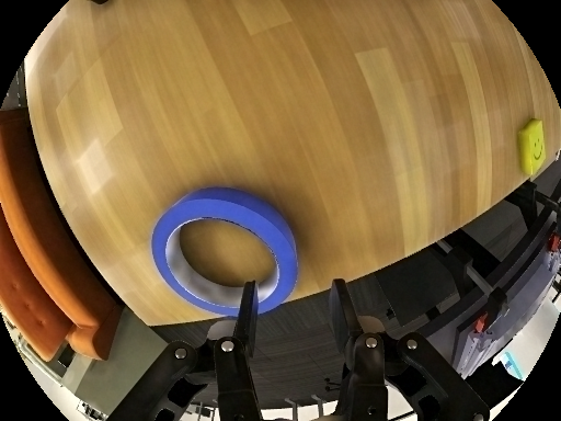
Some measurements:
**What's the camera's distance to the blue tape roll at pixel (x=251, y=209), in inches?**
4.3 in

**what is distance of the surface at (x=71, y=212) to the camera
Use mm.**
136 mm

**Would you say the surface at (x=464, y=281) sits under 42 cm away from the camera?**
yes

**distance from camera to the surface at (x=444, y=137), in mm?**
112 mm

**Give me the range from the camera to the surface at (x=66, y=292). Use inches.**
26.5 in

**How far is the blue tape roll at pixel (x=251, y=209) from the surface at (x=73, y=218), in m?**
0.206 m

